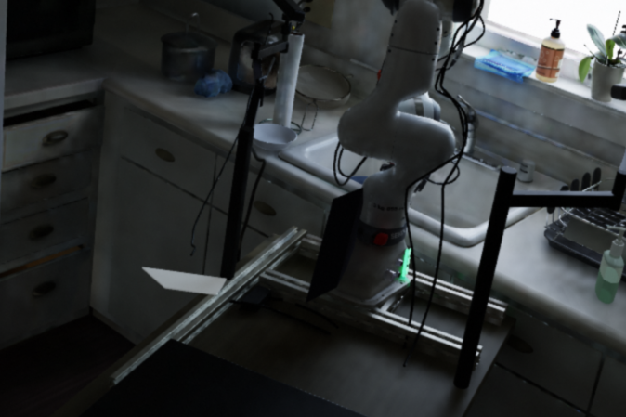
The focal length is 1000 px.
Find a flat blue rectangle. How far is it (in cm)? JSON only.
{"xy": [494, 63], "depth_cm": 289.4}
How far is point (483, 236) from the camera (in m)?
2.430
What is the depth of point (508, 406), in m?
2.343
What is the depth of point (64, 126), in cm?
288.6
